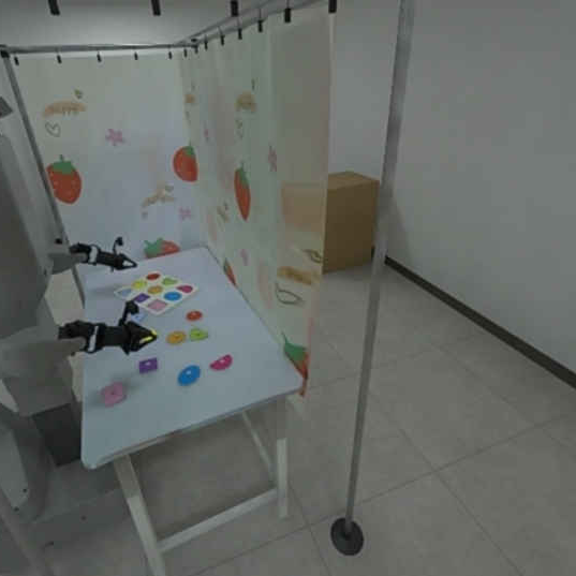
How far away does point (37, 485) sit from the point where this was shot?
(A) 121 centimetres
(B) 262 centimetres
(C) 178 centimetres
A
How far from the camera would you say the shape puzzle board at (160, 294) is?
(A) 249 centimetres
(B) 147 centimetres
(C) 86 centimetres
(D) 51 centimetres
B
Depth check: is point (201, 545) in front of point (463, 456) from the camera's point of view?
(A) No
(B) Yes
B
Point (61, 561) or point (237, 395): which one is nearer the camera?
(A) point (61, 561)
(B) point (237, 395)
B
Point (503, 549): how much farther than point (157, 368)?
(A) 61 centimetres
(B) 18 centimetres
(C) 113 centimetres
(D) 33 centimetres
D
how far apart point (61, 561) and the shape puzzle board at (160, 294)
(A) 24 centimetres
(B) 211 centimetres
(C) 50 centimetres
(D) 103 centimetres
D
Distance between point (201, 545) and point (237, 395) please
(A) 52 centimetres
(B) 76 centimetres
B
